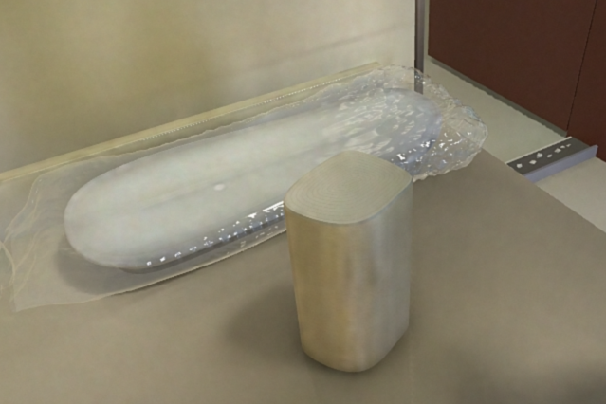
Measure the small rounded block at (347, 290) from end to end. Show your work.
Actual size ≈ 11.2 cm
Edges: (347, 151), (347, 371)
Size in the image = 371 - 151 = 220 px
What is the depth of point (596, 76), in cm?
169.3
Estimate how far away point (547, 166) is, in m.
1.727
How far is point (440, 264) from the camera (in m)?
0.334
